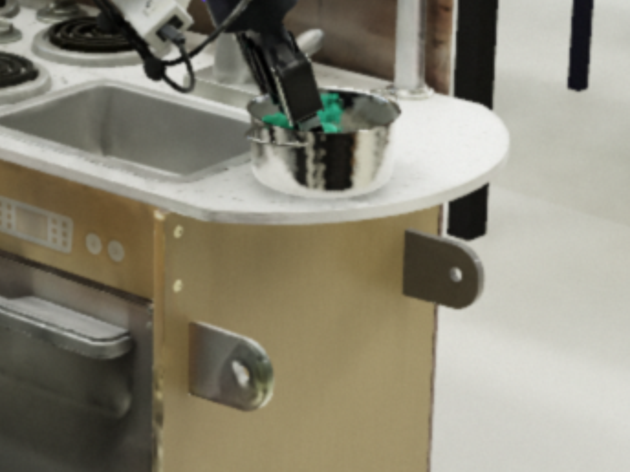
[request] The point at [317, 326] — depth?
[reply] 7.6 feet.
[request] Give me the range from the camera to the silver pot seen at [361, 152].
[reply] 6.9 feet.
[request] Tell me how far into the scene the point at [281, 407] sits, measured from the camera.
[reply] 7.6 feet.
[request] Quick one: the point at [19, 53] or the point at [242, 341], which is farther out from the camera?
[reply] The point at [19, 53].
[request] Quick one: depth of the point at [466, 154]?
[reply] 7.3 feet.
[request] What's the distance from my viewpoint to the point at [118, 64]?
[reply] 8.0 feet.
[request] Find the distance between the point at [108, 37] and the camera.
[reply] 8.1 feet.
